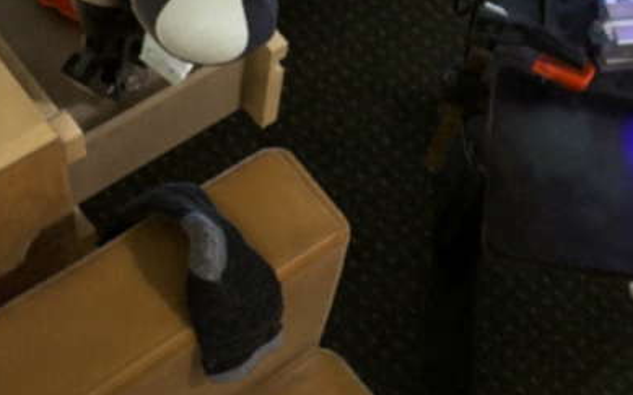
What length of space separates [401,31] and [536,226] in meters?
1.00

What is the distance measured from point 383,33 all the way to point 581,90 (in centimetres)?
94.7

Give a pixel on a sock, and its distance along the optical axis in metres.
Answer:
(249, 321), 0.887 metres

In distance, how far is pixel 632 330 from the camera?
1.66 meters

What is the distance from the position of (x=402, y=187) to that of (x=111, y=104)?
2.310 ft

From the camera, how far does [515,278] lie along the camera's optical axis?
1681 mm

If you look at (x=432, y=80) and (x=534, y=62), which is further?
(x=432, y=80)

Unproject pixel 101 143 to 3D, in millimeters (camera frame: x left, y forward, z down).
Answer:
(188, 1006, -47)

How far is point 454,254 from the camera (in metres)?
1.54

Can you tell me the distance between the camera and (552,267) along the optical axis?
0.89 m

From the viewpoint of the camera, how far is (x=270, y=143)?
1736 mm

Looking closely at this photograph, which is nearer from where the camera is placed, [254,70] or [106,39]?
[106,39]

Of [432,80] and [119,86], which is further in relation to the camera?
[432,80]

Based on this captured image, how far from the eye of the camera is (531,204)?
0.90 meters

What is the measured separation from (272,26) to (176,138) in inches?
12.70

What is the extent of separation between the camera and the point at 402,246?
1.68 meters

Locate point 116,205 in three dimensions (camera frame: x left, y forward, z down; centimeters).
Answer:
(29.1, 166.2, 1.2)

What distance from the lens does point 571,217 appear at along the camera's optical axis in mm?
903
